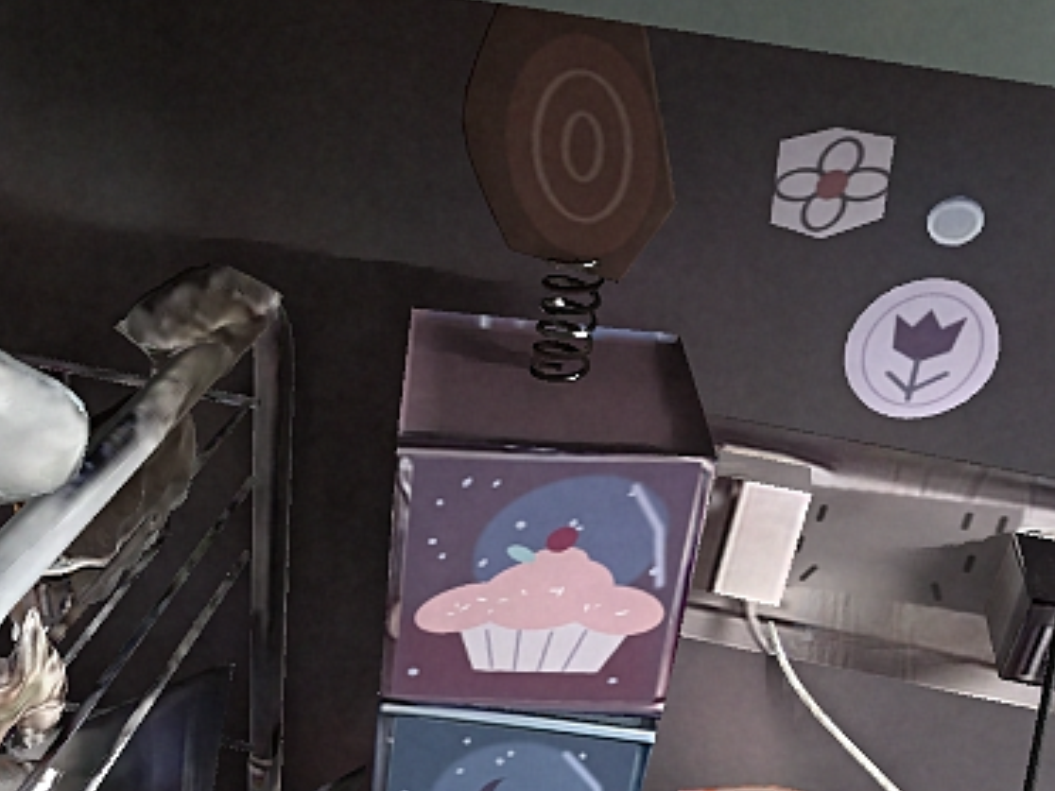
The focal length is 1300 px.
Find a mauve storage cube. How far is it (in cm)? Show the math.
Pixel: (611, 426)
Edge pixels: (408, 347), (691, 372)
Apparent span = √((691 - 408)² + (372 - 347)²) = 284 px
Actual span ≈ 8.9 cm
Depth = focal length · actual span / apparent span = 1300 · 8.9 / 284 = 40.7 cm
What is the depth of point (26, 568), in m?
0.309
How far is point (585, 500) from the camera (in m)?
0.361
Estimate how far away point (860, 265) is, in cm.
44.7
